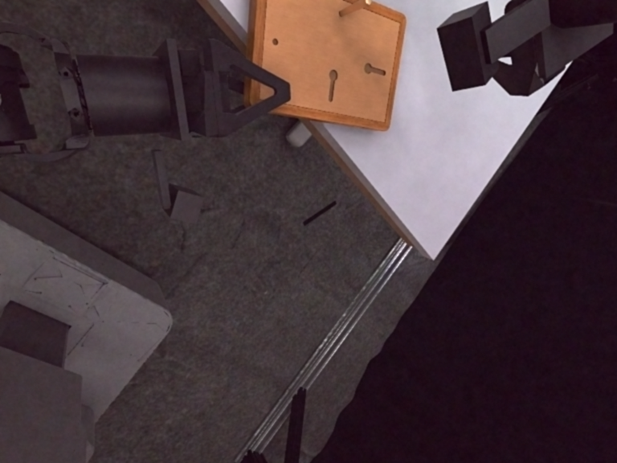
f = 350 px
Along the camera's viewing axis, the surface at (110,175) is 0.92 meters out.
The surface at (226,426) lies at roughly 1.32 meters from the camera.
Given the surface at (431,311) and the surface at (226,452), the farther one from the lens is the surface at (431,311).
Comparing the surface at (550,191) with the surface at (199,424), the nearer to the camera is the surface at (199,424).
